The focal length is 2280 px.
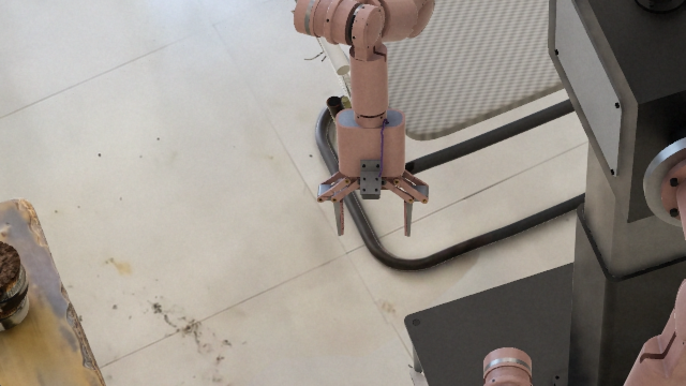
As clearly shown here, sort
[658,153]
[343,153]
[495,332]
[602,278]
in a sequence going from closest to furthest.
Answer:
1. [658,153]
2. [343,153]
3. [602,278]
4. [495,332]

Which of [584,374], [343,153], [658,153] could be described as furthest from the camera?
[584,374]

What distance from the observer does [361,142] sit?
9.637ft

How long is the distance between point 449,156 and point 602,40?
119.4 centimetres

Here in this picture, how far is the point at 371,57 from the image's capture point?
2865mm

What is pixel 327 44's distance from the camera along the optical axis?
3619 millimetres

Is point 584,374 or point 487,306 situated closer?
point 584,374

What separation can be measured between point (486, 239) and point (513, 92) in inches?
16.44

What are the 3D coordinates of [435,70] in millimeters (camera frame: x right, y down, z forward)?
(164, -217, 4035)

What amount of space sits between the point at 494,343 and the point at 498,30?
58.4 centimetres

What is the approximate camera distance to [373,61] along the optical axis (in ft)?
9.379

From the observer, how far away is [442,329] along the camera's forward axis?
3880mm

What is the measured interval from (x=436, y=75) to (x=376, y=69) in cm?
116.9

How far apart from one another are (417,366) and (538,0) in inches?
27.25

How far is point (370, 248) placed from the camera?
4332 mm

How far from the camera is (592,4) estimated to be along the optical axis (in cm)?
279.9

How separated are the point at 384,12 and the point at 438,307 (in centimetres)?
107.0

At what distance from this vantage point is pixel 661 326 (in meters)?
3.418

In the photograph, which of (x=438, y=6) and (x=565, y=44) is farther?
(x=438, y=6)

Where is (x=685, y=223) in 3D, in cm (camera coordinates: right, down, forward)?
(40.7, 3.6, 271.4)

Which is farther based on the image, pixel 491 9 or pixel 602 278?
pixel 491 9

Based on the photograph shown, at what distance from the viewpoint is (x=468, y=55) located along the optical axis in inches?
159.35

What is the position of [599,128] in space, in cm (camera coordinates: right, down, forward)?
(32.9, -8.3, 292.7)
